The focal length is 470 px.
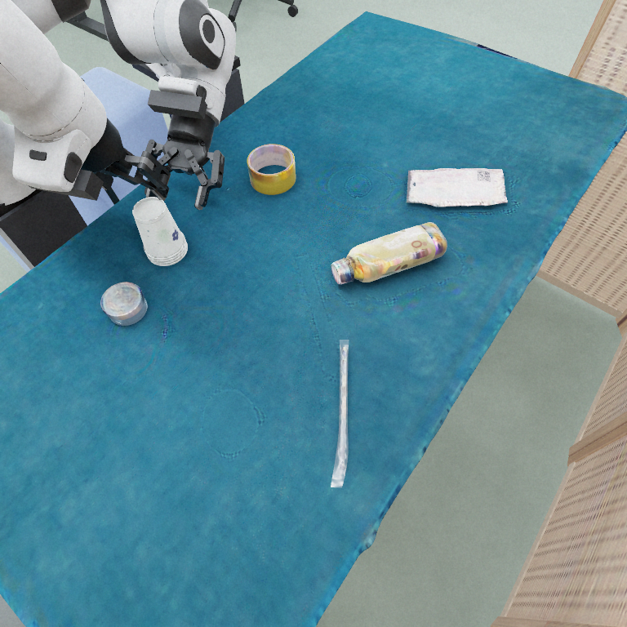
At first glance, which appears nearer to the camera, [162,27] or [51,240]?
[162,27]

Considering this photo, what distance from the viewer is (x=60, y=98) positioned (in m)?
0.49

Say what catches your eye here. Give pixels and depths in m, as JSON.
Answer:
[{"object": "yellow tape roll", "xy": [286, 182], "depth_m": 0.897}, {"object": "yellow drink bottle", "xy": [389, 249], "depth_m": 0.758}, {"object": "wrapped straw", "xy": [335, 476], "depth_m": 0.627}]

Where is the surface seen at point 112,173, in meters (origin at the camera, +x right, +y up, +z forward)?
(-0.266, 0.185, 0.627)

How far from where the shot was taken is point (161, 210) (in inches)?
30.09

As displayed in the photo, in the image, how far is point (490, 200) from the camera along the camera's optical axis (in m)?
0.87

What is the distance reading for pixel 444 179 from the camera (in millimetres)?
898

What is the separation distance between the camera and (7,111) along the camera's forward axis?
1.540ft

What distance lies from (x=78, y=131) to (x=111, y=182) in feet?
0.69

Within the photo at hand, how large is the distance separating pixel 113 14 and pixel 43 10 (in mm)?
305

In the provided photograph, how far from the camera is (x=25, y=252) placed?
0.97m

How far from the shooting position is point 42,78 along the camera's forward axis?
0.46 m

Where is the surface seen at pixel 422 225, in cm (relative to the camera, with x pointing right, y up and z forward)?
(18.1, 14.6, 78.7)

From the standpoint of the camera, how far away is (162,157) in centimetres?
82.8

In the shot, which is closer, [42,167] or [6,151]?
[42,167]

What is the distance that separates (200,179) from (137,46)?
221mm

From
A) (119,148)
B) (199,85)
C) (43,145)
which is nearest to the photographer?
(43,145)

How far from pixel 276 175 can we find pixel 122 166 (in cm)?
31.9
